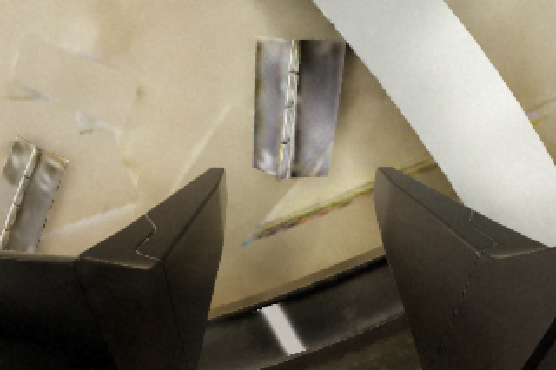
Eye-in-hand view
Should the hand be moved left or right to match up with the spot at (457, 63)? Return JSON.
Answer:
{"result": "right"}
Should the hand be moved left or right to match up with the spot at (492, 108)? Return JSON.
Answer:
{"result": "right"}
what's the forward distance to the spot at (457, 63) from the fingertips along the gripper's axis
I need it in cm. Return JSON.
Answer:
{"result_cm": 2.8}
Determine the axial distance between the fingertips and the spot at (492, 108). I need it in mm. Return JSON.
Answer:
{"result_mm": 20}
